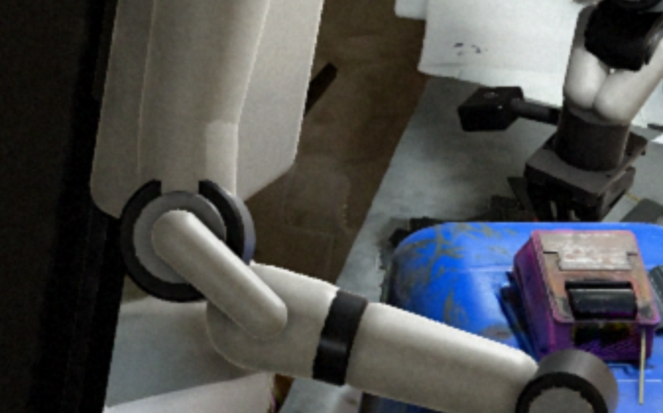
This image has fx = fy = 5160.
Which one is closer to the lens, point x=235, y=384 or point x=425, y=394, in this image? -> Point x=425, y=394.
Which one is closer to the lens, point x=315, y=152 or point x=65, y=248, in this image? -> Point x=65, y=248.
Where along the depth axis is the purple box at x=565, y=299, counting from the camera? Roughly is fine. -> About 3.7 m.
